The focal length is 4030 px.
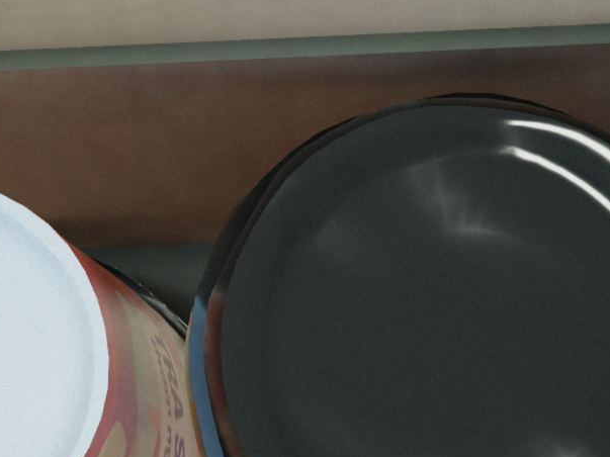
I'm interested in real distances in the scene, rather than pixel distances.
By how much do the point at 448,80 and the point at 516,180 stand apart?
0.036 meters

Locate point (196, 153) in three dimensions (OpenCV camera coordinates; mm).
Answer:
(-18, -12, 658)

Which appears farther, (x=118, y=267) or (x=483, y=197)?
(x=118, y=267)

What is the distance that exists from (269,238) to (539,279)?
0.039 metres

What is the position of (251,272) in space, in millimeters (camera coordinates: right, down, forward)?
(-8, 6, 580)

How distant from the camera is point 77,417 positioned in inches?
22.91

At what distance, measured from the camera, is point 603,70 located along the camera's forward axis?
61.2cm

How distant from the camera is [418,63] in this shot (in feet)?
1.980

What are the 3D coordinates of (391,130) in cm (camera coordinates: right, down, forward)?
(1.3, -1.4, 58.4)

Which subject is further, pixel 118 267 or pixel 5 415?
pixel 118 267

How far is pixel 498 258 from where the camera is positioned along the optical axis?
1.910ft

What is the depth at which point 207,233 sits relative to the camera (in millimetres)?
722

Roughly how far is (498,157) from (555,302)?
2.3cm

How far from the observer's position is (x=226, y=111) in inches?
24.79

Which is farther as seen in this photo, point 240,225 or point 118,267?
point 118,267

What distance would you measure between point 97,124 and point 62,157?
0.023m

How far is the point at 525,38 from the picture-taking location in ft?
1.956

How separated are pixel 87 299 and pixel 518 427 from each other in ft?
0.212

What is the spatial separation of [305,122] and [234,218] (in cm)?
4.2

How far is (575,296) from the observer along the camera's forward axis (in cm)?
58.0

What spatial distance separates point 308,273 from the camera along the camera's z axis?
0.582 meters
